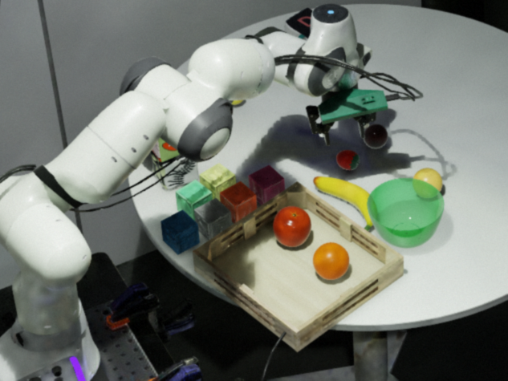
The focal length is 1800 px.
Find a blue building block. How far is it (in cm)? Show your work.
Location: (180, 237)
Endpoints: (171, 215), (189, 248)
Size in the image = √((189 − 171)² + (248 − 215)²) = 38 px
Physical size ≈ 7.4 cm
Depth = focal length × physical size ÷ size in the image = 1800 × 7.4 ÷ 38 = 350.5 cm
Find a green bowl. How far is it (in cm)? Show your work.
Location: (420, 208)
Endpoints: (380, 184), (432, 236)
Size in the image = √((432 − 380)² + (236 − 184)²) = 74 px
Physical size ≈ 15.0 cm
Depth = focal length × physical size ÷ size in the image = 1800 × 15.0 ÷ 74 = 364.9 cm
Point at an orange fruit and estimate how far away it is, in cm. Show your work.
Location: (335, 264)
Endpoints: (317, 247), (344, 274)
Size in the image = √((344 − 317)² + (274 − 247)²) = 38 px
Physical size ≈ 7.1 cm
Depth = focal length × physical size ÷ size in the image = 1800 × 7.1 ÷ 38 = 336.3 cm
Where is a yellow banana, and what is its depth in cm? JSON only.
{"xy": [351, 195], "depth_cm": 360.5}
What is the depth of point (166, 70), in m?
3.126
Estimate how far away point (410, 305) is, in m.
3.411
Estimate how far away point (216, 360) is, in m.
4.304
